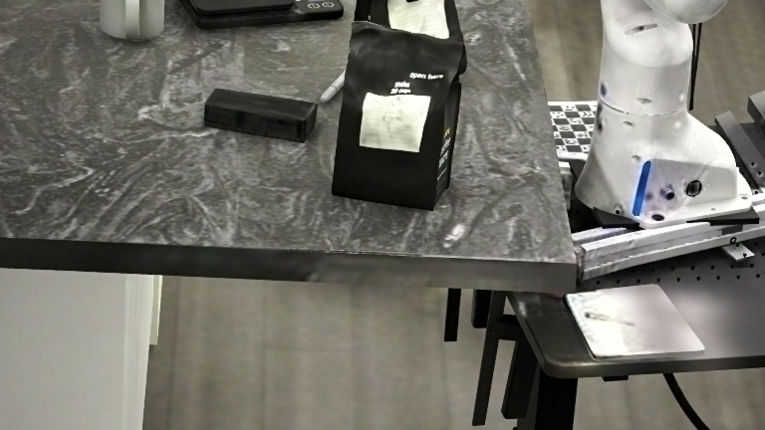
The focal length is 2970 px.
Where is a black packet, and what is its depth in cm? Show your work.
Position in the image: (385, 84)
Edges: (387, 204), (410, 32)
Size in the image = √((410 − 387)² + (204 − 32)²) = 174 px
Physical size ≈ 20.2 cm
Distance from the camera = focal length × physical size ÷ size in the image = 2970 × 20.2 ÷ 174 = 344.8 cm
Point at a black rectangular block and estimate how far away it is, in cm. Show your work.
Position in the image: (272, 118)
Edges: (204, 105), (314, 123)
Size in the image = √((314 − 204)² + (123 − 105)²) = 111 px
Physical size ≈ 13.0 cm
Distance from the camera = focal length × physical size ÷ size in the image = 2970 × 13.0 ÷ 111 = 347.8 cm
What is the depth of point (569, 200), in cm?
383.2
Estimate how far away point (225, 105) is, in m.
3.47
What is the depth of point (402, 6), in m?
3.53
